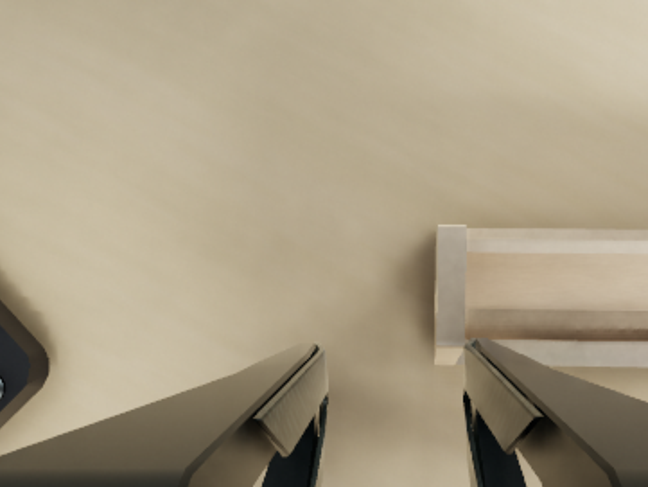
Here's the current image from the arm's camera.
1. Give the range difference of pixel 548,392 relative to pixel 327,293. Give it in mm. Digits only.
-125
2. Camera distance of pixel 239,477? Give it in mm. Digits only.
71
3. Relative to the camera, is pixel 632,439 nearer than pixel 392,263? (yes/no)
yes
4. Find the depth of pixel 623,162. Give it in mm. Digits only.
194
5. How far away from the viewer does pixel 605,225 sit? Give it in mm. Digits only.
192
